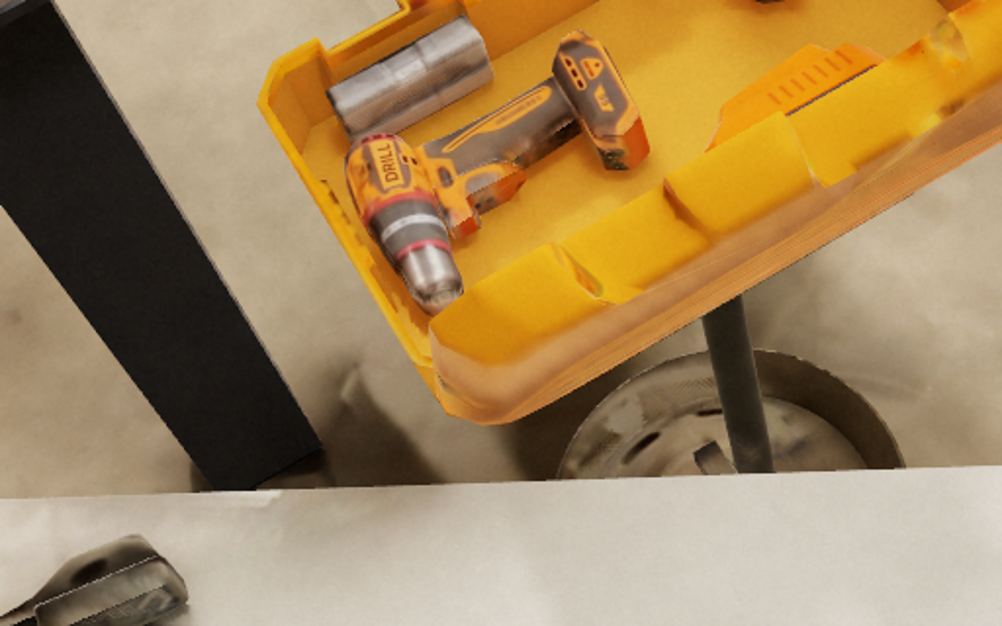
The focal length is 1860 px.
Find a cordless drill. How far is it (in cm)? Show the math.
Position in the image: (398, 204)
Edge pixels: (374, 243), (621, 78)
Apparent size = sqrt((621 - 374)**2 + (243 - 78)**2) = 297 px
Actual size ~ 21.5 cm
Distance = focal length * actual size / apparent size = 1860 * 21.5 / 297 = 134.6 cm
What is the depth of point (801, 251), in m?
1.167
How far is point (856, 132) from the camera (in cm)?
93.7
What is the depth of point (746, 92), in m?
1.297
